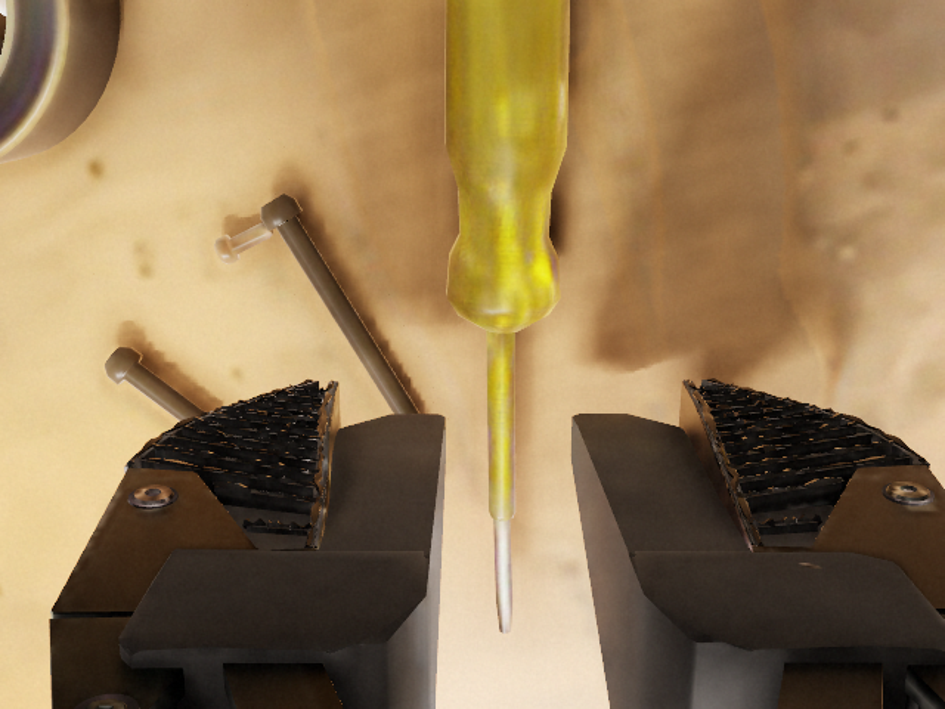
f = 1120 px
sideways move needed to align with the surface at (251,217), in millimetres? Left: 45 millimetres
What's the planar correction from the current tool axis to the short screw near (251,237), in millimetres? Left: 44 millimetres / up: 28 millimetres
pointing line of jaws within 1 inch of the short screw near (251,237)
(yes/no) No
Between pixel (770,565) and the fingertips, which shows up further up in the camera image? The fingertips
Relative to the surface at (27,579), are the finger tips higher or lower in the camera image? Higher
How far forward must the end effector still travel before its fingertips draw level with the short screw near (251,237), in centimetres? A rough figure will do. About 2 centimetres
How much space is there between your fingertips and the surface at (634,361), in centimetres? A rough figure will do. About 3 centimetres
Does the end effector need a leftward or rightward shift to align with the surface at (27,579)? Left
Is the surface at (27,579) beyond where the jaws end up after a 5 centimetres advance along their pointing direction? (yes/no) No
